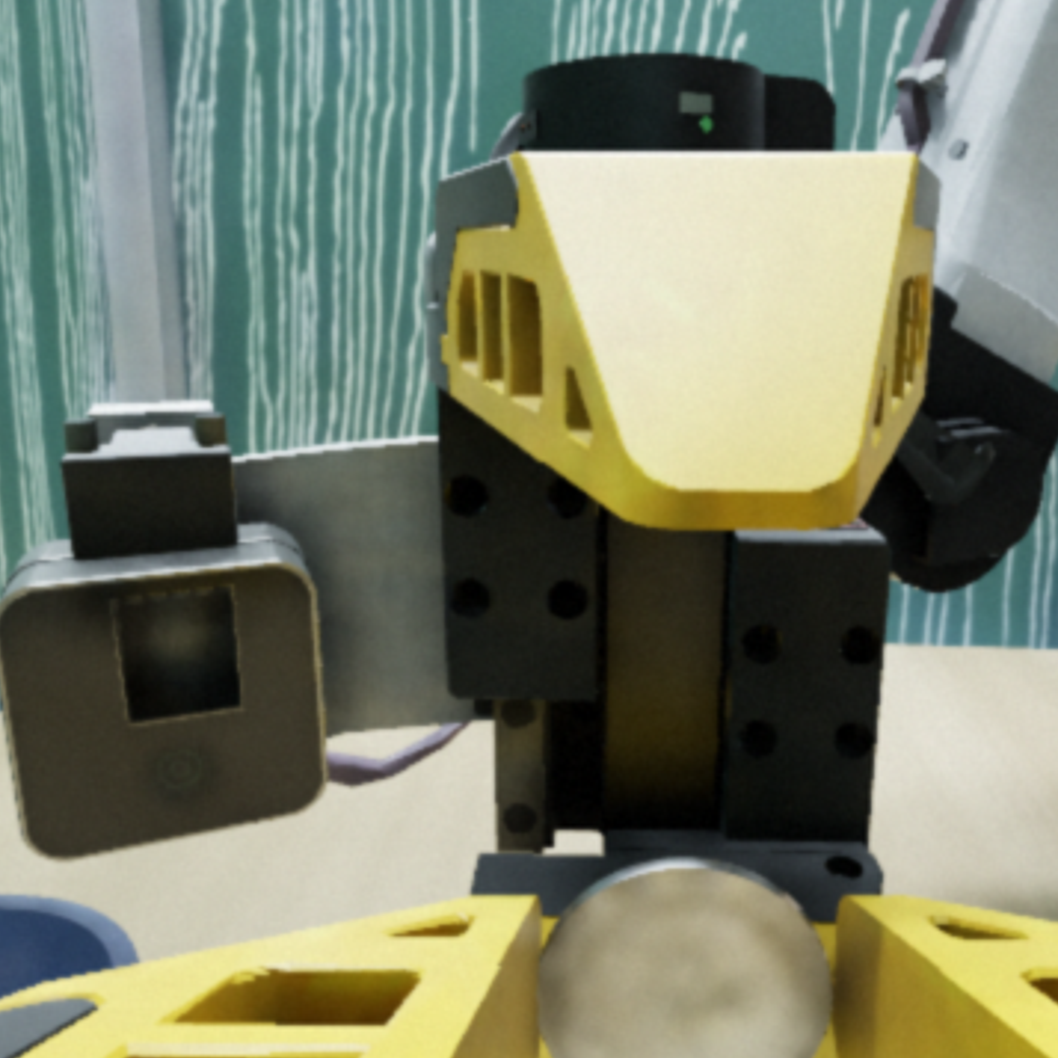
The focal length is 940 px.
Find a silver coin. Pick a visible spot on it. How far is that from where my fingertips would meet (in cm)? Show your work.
Where the fingertips would meet: pixel (682, 957), depth ≈ 7.7 cm
Silver coin: pixel (709, 1015), depth ≈ 7.6 cm
Forward = object depth − fingertip depth = 7.6 − 7.7 = -0.1 cm
Right of the fingertips ≈ 0.2 cm
Down from the fingertips ≈ 0.4 cm
Total distance = √(forward² + right² + down²) = √((-0.1)² + 0.2² + 0.4²) = 0.5 cm
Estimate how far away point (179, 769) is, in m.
0.14
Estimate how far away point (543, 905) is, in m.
0.14
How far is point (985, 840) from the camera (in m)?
0.41
